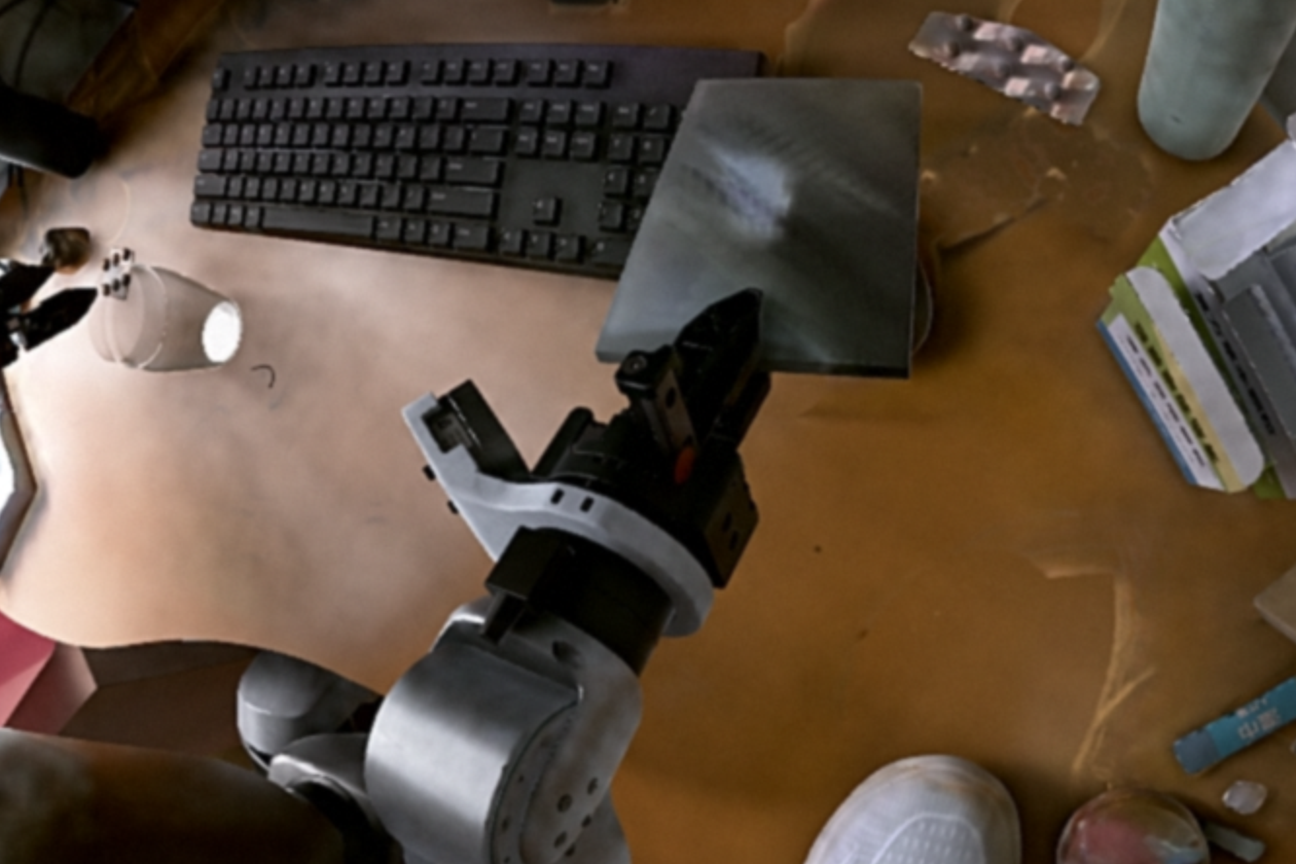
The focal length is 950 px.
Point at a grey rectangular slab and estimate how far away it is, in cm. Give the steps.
Location: (847, 195)
Edge pixels: (644, 215), (916, 230)
Size in the image = sqrt((916 - 644)^2 + (230 - 215)^2) = 272 px
Physical size ≈ 10.8 cm
Depth = focal length * physical size / size in the image = 950 * 10.8 / 272 = 37.7 cm
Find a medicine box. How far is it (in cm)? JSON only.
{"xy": [1199, 382], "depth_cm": 33.0}
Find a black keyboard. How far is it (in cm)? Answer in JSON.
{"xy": [378, 135], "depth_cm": 54.6}
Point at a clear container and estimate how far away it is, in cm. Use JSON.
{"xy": [170, 327], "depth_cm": 52.4}
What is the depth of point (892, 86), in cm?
42.1
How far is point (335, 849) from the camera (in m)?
0.48
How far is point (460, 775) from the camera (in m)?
0.21
